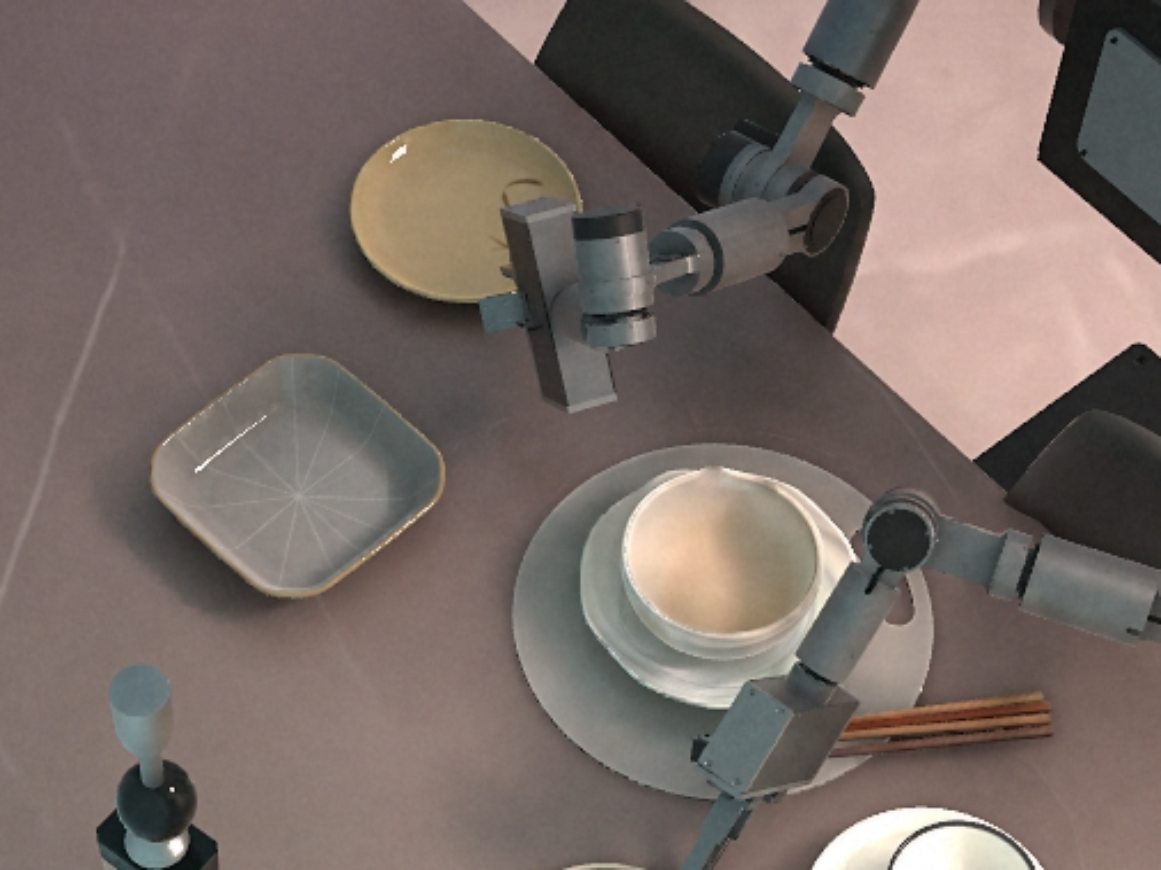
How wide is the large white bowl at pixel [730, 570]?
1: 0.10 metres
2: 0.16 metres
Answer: 2: 0.16 metres
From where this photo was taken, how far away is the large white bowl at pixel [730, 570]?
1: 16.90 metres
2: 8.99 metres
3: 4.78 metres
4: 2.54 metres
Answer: 4: 2.54 metres
